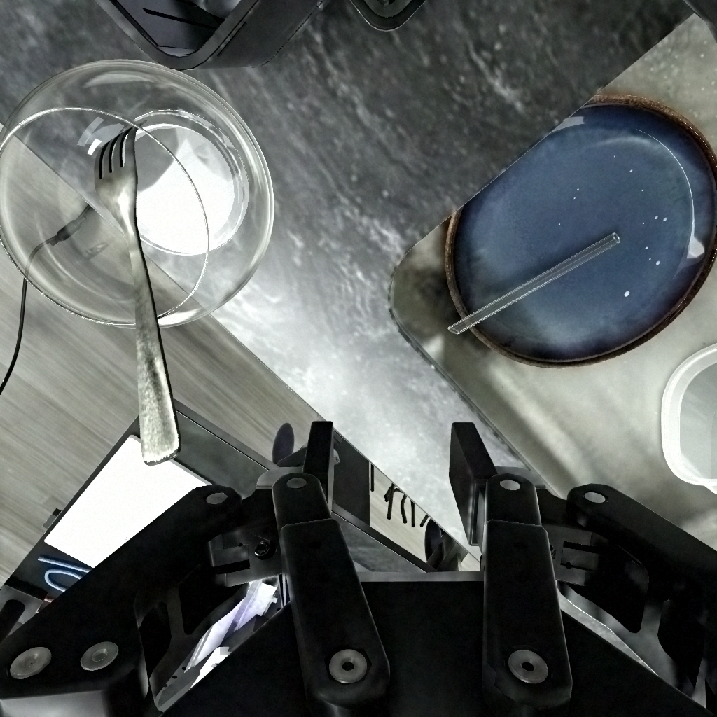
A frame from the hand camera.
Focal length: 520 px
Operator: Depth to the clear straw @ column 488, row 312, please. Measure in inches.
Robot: 17.4 inches
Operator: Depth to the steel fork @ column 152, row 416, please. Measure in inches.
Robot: 8.2 inches
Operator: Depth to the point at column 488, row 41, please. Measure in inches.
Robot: 10.4 inches
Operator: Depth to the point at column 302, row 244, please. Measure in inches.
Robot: 12.3 inches
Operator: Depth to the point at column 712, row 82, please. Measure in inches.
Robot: 15.5 inches
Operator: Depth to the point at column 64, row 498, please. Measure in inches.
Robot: 61.5 inches
